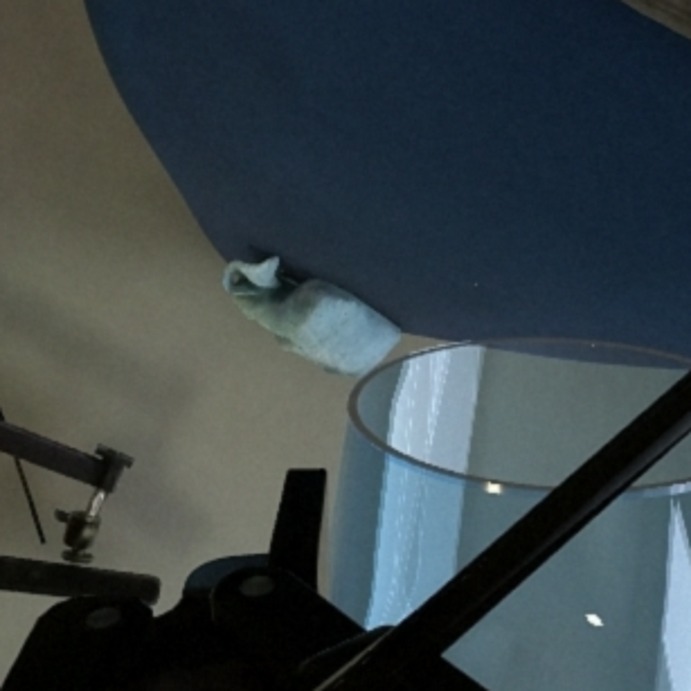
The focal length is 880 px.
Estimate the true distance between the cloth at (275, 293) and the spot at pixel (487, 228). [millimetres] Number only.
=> 353
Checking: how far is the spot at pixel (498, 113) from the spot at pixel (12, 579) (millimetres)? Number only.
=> 672
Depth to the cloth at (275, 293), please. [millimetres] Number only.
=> 719
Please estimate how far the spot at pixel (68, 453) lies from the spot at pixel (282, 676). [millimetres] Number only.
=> 769
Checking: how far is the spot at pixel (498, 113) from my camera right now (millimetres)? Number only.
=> 276
